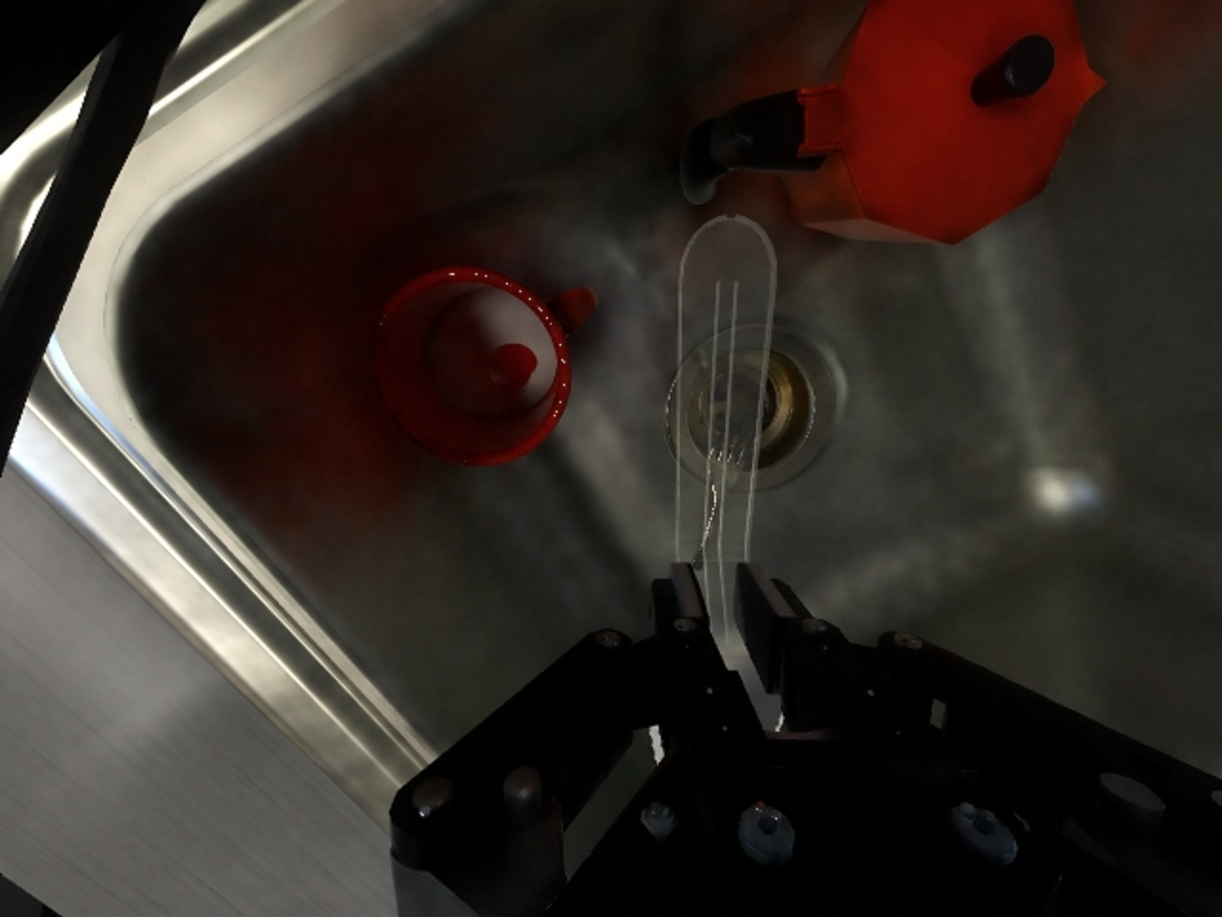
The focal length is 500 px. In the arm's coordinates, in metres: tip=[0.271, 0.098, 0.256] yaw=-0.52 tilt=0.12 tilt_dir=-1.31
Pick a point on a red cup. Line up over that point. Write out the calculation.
Red cup: pixel (482, 446)
Going straight down, the gripper lands at: (640, 448)
Offset right in the picture ≈ -0.091 m
Offset up in the picture ≈ 0.020 m
Picture right, in the arm's axes = (cos(yaw), sin(yaw)) = (cos(-0.52), sin(-0.52)) = (0.868, -0.497)
Picture up, in the arm's axes = (-sin(yaw), cos(yaw)) = (0.497, 0.868)
Move = offset right × picture right + offset up × picture up = -0.091 × (0.868, -0.497) + 0.020 × (0.497, 0.868) = (-0.069, 0.063) m
Target = tip + move = (0.271, 0.098) + (-0.069, 0.063) = (0.202, 0.161) m
Length of the move = √((-0.069)² + 0.063²) = 0.093 m
Already lined up (within 0.02 m)? 0.093 ≥ 0.02, so no
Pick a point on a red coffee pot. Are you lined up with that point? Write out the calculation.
Red coffee pot: pixel (1003, 81)
Going straight down, the gripper lands at: (640, 448)
Offset right in the picture ≈ 0.107 m
Offset up in the picture ≈ 0.164 m
Picture right, in the arm's axes = (cos(yaw), sin(yaw)) = (cos(-0.52), sin(-0.52)) = (0.868, -0.497)
Picture up, in the arm's axes = (-sin(yaw), cos(yaw)) = (0.497, 0.868)
Move = offset right × picture right + offset up × picture up = 0.107 × (0.868, -0.497) + 0.164 × (0.497, 0.868) = (0.174, 0.089) m
Target = tip + move = (0.271, 0.098) + (0.174, 0.089) = (0.445, 0.187) m
Length of the move = √(0.174² + 0.089²) = 0.195 m
Lined up (within 0.02 m)? 0.195 ≥ 0.02, so no
